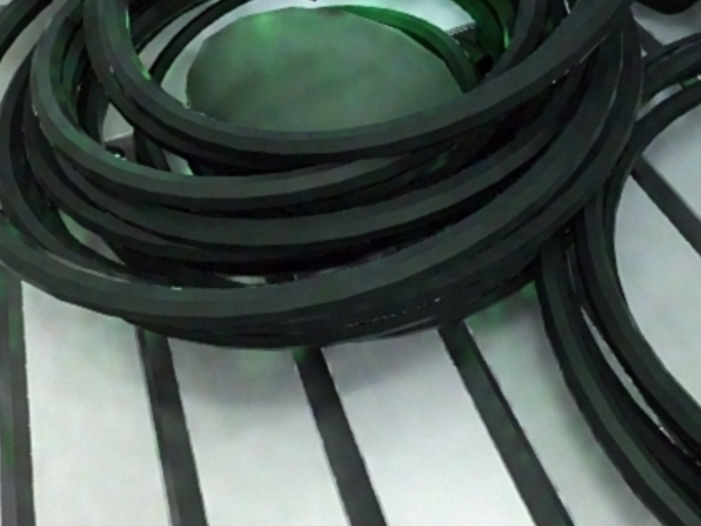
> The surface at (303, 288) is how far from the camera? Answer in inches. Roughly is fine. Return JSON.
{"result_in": 5}
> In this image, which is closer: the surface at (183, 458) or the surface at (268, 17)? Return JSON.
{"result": "surface at (183, 458)"}
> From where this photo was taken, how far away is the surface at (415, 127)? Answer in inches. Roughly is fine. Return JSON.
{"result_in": 5}
